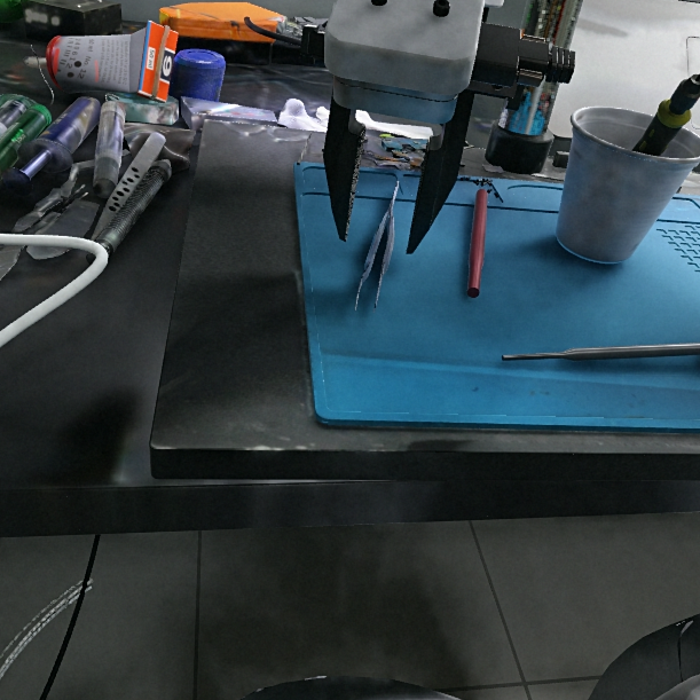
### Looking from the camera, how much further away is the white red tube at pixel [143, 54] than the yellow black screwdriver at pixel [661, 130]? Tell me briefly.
0.173 m behind.

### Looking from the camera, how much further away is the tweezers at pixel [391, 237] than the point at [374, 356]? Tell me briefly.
0.066 m behind.

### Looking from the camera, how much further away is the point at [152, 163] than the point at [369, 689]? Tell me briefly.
0.169 m behind.

